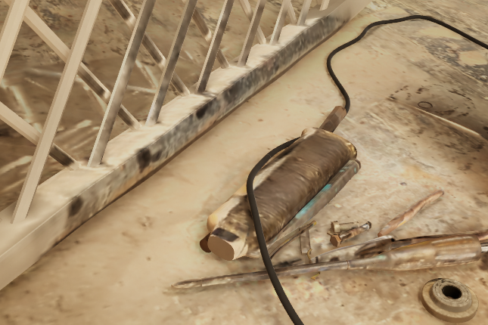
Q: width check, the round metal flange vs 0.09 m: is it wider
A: No.
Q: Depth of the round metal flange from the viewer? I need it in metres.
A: 0.663
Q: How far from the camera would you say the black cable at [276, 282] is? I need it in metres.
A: 0.629
